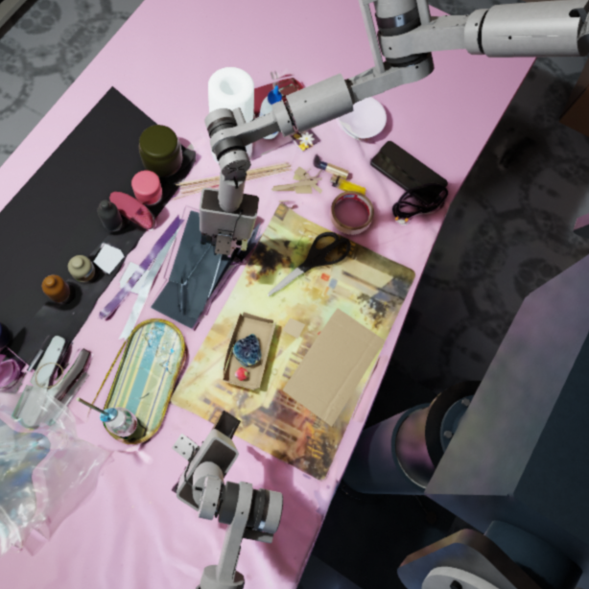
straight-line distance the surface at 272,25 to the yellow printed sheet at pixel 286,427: 38.0 inches
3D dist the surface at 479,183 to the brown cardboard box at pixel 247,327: 52.6 inches
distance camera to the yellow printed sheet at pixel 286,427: 44.2 inches
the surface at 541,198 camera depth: 85.2 inches
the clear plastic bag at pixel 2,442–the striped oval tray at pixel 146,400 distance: 10.4 inches
